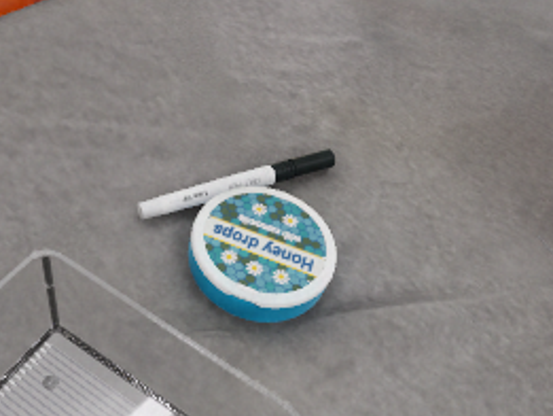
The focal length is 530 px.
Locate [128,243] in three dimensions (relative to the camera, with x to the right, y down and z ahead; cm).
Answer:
(-8.4, 2.0, 28.4)

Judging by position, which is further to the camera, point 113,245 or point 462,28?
point 462,28

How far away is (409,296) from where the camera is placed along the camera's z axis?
303 mm

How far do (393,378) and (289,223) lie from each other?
95 mm

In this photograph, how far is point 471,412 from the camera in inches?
10.64

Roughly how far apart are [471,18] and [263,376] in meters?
0.436

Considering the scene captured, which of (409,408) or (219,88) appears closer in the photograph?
(409,408)

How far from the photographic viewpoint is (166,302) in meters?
0.264

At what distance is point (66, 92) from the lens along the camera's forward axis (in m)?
0.352

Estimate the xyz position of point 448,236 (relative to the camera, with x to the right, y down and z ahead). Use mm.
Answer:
(102, 19, 348)

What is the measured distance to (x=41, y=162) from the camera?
0.306 m

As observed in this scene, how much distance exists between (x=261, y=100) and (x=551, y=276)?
0.710ft

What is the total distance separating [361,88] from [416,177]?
0.095 metres

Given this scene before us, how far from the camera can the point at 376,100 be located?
42.6 cm

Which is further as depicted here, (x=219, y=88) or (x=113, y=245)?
(x=219, y=88)

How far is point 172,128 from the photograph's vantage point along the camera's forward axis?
352 mm

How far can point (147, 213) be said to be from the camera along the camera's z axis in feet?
0.954

